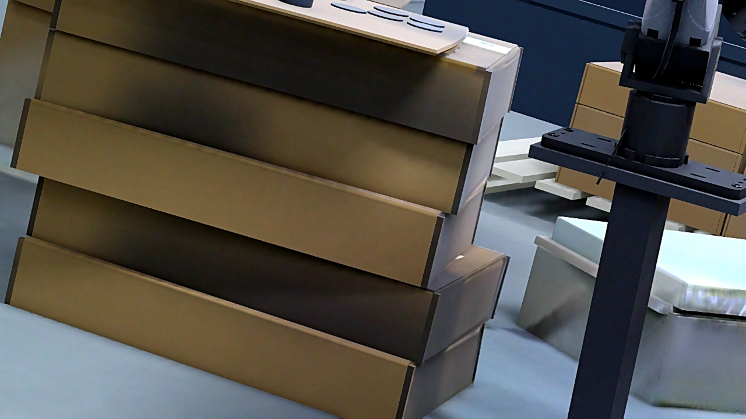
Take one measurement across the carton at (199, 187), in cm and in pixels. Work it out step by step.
True size ≈ 52.4 cm
Edges: (12, 153), (474, 237)
Size in the image = sqrt((474 - 12)^2 + (237 - 153)^2) = 470 px
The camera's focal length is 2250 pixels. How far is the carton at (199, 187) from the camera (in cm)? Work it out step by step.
Depth = focal length * true size / size in the image = 2250 * 52.4 / 470 = 250.9 cm
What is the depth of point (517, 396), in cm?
266.2
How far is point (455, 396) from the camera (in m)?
2.60
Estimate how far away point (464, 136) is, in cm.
234.5
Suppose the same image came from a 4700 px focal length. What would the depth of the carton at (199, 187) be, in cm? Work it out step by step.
Depth = focal length * true size / size in the image = 4700 * 52.4 / 470 = 524.0 cm
